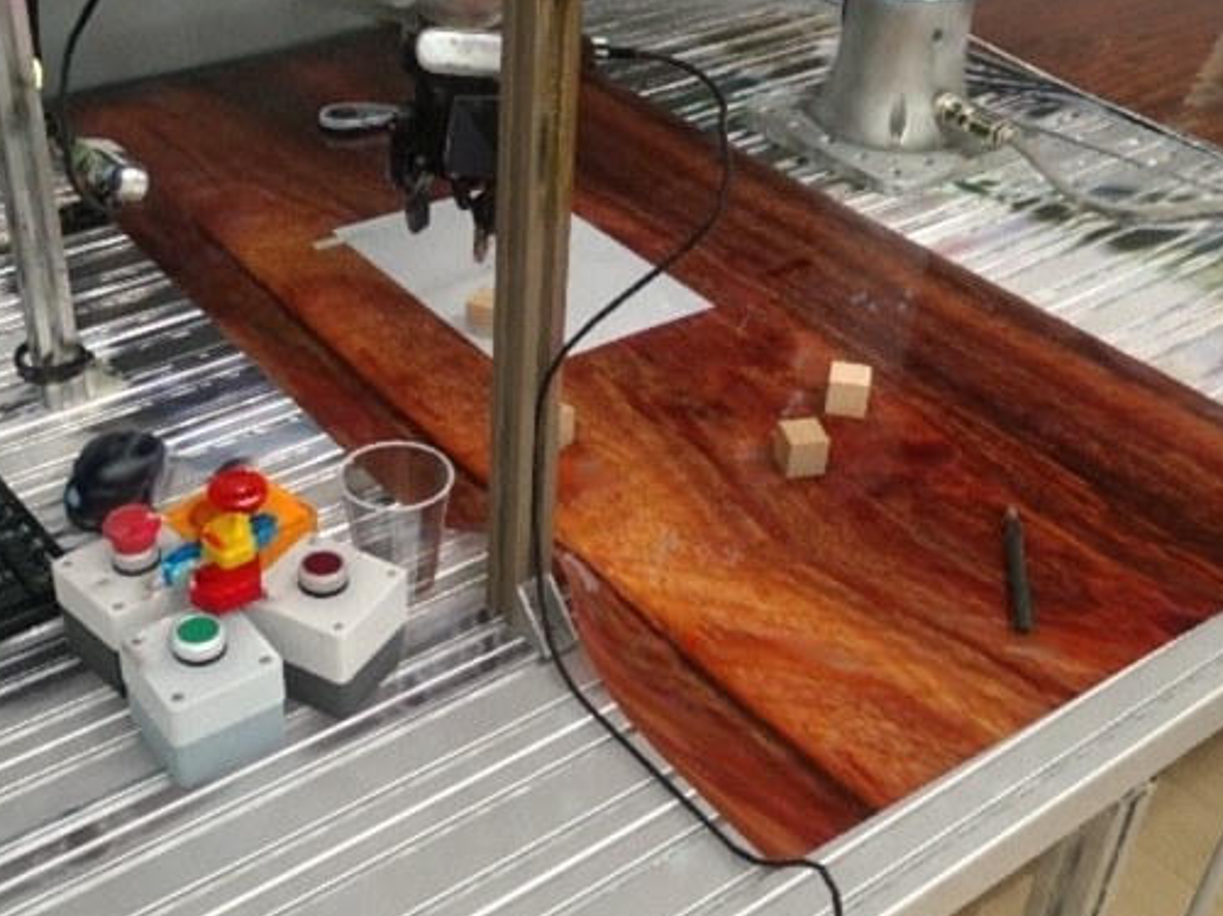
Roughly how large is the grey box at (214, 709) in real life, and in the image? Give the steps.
Real size ≈ 9.3 cm
Edge pixels: (176, 613), (236, 764)
Size in the image = √((236 - 176)² + (764 - 613)²) = 162 px
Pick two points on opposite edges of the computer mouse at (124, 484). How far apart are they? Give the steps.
Real size ≈ 6.1 cm
Edge pixels: (73, 467), (157, 495)
Size in the image = √((157 - 73)² + (495 - 467)²) = 89 px
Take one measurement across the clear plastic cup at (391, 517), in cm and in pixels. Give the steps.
Real size ≈ 6.5 cm
Edge pixels: (344, 509), (444, 527)
Size in the image = √((444 - 344)² + (527 - 509)²) = 102 px
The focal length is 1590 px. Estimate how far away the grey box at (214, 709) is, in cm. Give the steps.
Depth = focal length × real size / size in the image = 1590 × 9.3 / 162 = 91.3 cm
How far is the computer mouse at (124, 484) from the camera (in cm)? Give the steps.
Depth = focal length × real size / size in the image = 1590 × 6.1 / 89 = 109.0 cm
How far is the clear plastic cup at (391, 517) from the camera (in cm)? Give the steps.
Depth = focal length × real size / size in the image = 1590 × 6.5 / 102 = 101.3 cm
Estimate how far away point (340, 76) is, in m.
1.771
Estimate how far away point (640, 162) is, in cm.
159.9
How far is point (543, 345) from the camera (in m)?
0.923
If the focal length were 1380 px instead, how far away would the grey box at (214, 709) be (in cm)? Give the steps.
Depth = focal length × real size / size in the image = 1380 × 9.3 / 162 = 79.2 cm
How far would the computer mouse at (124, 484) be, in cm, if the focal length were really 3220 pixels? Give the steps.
Depth = focal length × real size / size in the image = 3220 × 6.1 / 89 = 220.7 cm
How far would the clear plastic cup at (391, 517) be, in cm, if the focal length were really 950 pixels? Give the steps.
Depth = focal length × real size / size in the image = 950 × 6.5 / 102 = 60.5 cm
